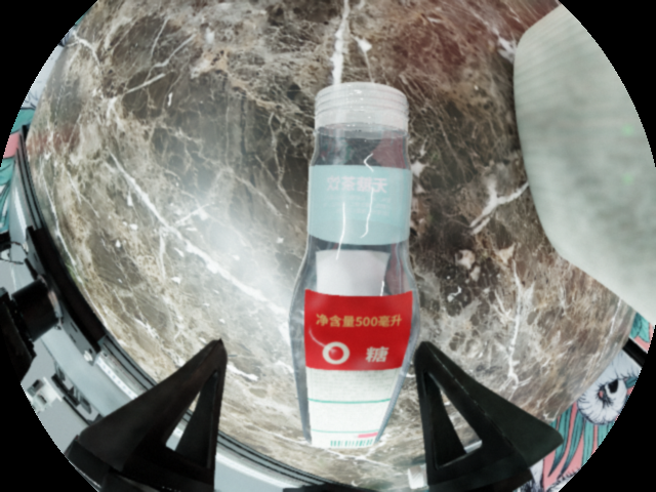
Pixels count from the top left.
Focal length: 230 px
depth at pixel 449,226 (cm)	12.5
Distance (pixel 538,375, the clear plastic bottle at 355,168) (cm)	33.3
more distant: pixel 390,53 or the clear plastic bottle at 355,168	pixel 390,53
pixel 314,309 or pixel 538,375 farther away	pixel 538,375
camera range to pixel 209,346 (cm)	8.7
depth of pixel 276,41 (cm)	9.6
camera depth of pixel 313,320 (cm)	8.1
